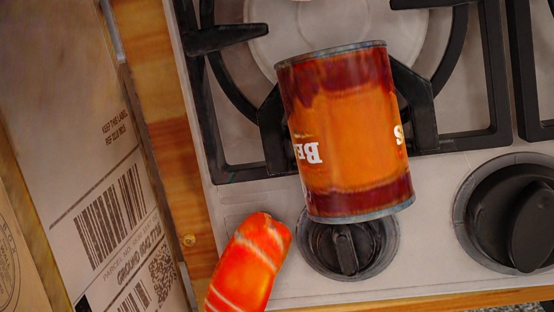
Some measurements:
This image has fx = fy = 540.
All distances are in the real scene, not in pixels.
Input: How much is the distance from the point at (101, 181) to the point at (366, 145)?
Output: about 12.1 centimeters
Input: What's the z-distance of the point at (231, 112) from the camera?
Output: about 26.1 centimeters
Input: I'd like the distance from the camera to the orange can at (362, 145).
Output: about 19.5 centimeters
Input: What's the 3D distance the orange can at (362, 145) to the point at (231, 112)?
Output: about 8.7 centimeters
